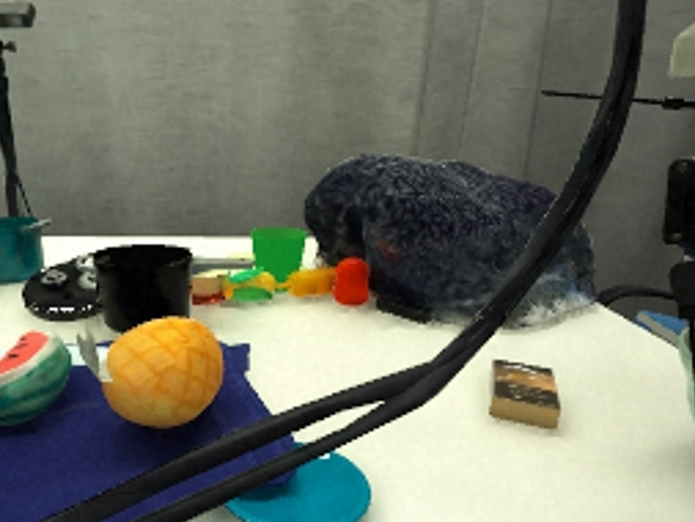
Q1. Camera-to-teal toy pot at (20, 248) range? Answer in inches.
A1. 25.6in

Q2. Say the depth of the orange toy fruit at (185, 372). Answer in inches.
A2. 13.0in

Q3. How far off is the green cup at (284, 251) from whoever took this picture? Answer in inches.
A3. 26.6in

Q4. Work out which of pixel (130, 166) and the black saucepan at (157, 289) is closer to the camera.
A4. the black saucepan at (157, 289)

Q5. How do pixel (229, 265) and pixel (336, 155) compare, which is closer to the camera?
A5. pixel (229, 265)

